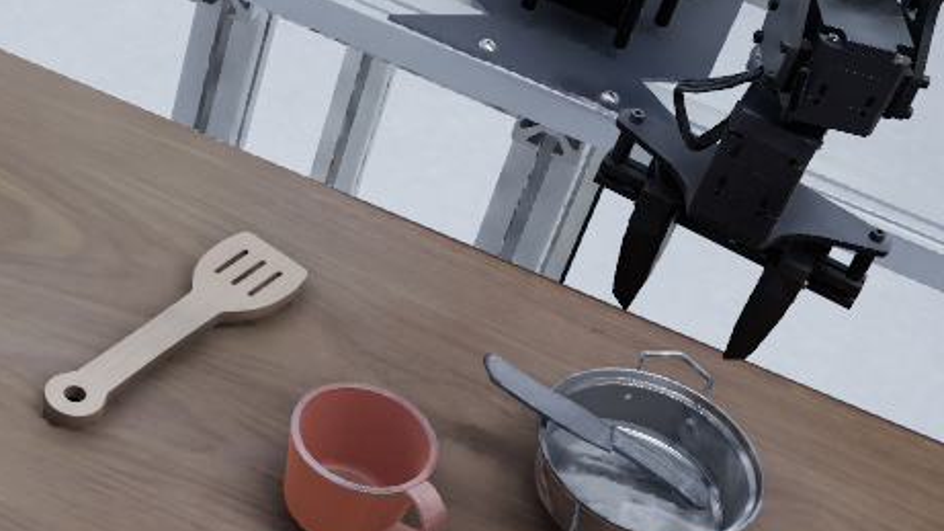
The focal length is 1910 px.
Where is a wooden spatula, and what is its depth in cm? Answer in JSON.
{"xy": [238, 263], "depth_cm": 86.0}
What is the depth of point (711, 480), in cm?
83.1
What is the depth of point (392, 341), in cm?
85.9
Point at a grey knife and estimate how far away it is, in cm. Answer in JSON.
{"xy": [517, 384], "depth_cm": 79.5}
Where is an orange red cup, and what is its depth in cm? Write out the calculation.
Pixel: (369, 482)
Opposite edges: (287, 466), (435, 466)
Size in the image = 435 - 287 = 148 px
Physical size ≈ 5.8 cm
Distance from the camera = focal length × physical size / size in the image = 1910 × 5.8 / 148 = 74.9 cm
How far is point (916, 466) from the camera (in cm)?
87.8
